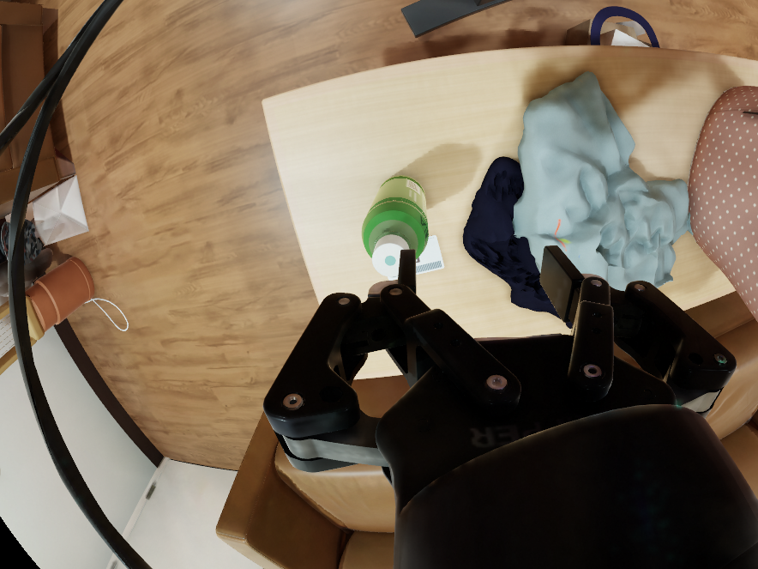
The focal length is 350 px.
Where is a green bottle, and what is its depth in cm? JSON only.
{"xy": [407, 220], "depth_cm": 30.7}
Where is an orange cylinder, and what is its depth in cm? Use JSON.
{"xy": [69, 284], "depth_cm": 90.1}
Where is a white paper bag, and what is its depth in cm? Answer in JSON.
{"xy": [51, 216], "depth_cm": 76.7}
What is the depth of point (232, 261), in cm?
99.8
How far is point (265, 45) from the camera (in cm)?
77.0
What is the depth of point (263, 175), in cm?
90.2
